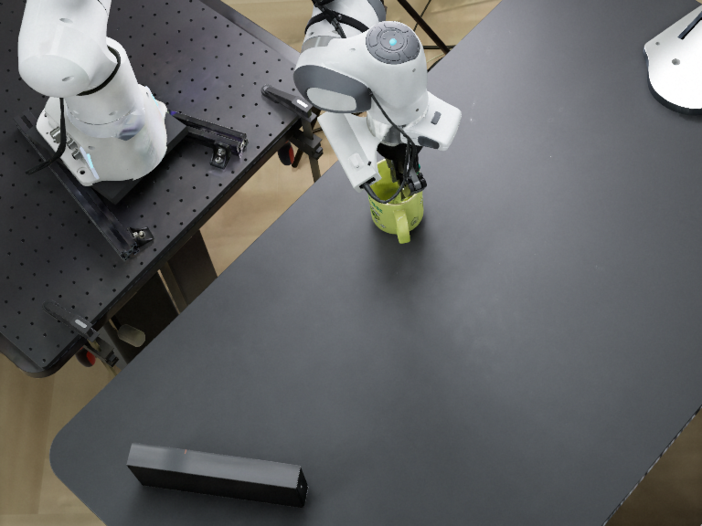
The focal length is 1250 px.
**what depth is the black box seen at (251, 472) at
In m, please.**
1.72 m.

**Compute the depth of point (638, 304) in camera coordinates. In m, please.**
1.89 m.

**What's the depth to point (635, 155)? In m, please.**
2.01 m.

**What is the depth value of point (532, 320)? In m, please.**
1.89 m.

**Please tell me the depth of point (623, 482) as seen from the camera. In m, please.**
1.76 m.

**Looking at this photo, what's the depth of point (444, 194)? In m, please.**
2.00 m.

